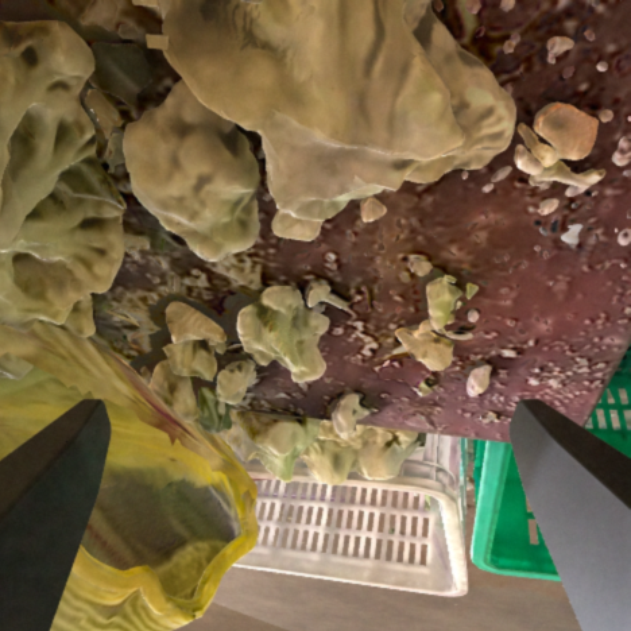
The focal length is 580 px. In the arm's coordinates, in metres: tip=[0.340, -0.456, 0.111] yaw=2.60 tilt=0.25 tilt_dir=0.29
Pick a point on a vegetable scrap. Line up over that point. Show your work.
Vegetable scrap: pixel (204, 367)
Spot straight below the gripper: (355, 139)
Error right in the picture ≈ -0.091 m
Error up in the picture ≈ -0.218 m
Picture right, in the arm's axes = (cos(yaw), sin(yaw)) = (cos(2.60), sin(2.60)) = (-0.857, 0.516)
Picture up, in the arm's axes = (-sin(yaw), cos(yaw)) = (-0.516, -0.857)
Move = error right · picture right + error up · picture up = -0.091 · (-0.857, 0.516) + (-0.218) · (-0.516, -0.857) = (0.190, 0.140) m
Target = tip + move = (0.340, -0.456) + (0.190, 0.140) = (0.530, -0.316) m
Length of the move = √(0.190² + 0.140²) = 0.236 m
Lined up to begin with (within 0.02 m)? 0.236 ≥ 0.02, so no
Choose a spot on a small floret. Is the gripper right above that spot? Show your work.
Small floret: pixel (444, 305)
Spot straight below the gripper: (355, 139)
Error right in the picture ≈ 0.056 m
Error up in the picture ≈ -0.131 m
Picture right, in the arm's axes = (cos(yaw), sin(yaw)) = (cos(2.60), sin(2.60)) = (-0.857, 0.516)
Picture up, in the arm's axes = (-sin(yaw), cos(yaw)) = (-0.516, -0.857)
Move = error right · picture right + error up · picture up = 0.056 · (-0.857, 0.516) + (-0.131) · (-0.516, -0.857) = (0.020, 0.141) m
Target = tip + move = (0.340, -0.456) + (0.020, 0.141) = (0.360, -0.315) m
Length of the move = √(0.020² + 0.141²) = 0.142 m
Lined up (within 0.02 m)? 0.142 ≥ 0.02, so no
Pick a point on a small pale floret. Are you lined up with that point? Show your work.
Small pale floret: pixel (298, 349)
Spot straight below the gripper: (355, 139)
Error right in the picture ≈ -0.025 m
Error up in the picture ≈ -0.182 m
Picture right, in the arm's axes = (cos(yaw), sin(yaw)) = (cos(2.60), sin(2.60)) = (-0.857, 0.516)
Picture up, in the arm's axes = (-sin(yaw), cos(yaw)) = (-0.516, -0.857)
Move = error right · picture right + error up · picture up = -0.025 · (-0.857, 0.516) + (-0.182) · (-0.516, -0.857) = (0.115, 0.143) m
Target = tip + move = (0.340, -0.456) + (0.115, 0.143) = (0.455, -0.313) m
Length of the move = √(0.115² + 0.143²) = 0.184 m
Lined up (within 0.02 m)? 0.184 ≥ 0.02, so no
